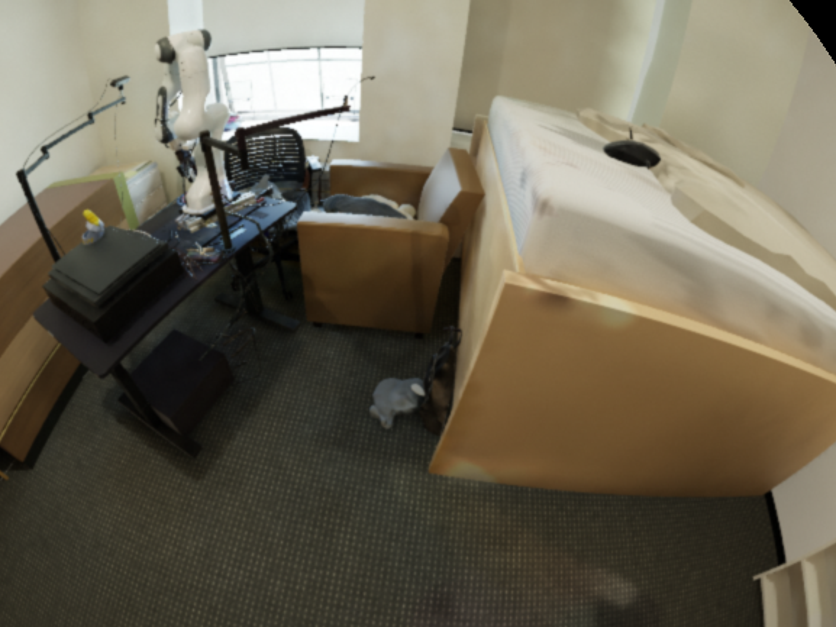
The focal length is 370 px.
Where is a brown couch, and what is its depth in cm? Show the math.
Position in the image: (394, 254)
Opposite edges: (297, 227), (457, 245)
Size in the image = √((457 − 297)² + (245 − 227)²) = 161 px
Real size ≈ 68.6 cm
Depth = focal length × real size / size in the image = 370 × 68.6 / 161 = 157.7 cm
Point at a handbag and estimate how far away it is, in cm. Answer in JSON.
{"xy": [436, 410], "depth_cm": 147.7}
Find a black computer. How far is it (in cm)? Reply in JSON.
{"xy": [110, 259], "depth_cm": 92.4}
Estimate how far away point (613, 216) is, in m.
0.619
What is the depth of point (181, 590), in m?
1.013
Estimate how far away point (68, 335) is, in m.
0.900
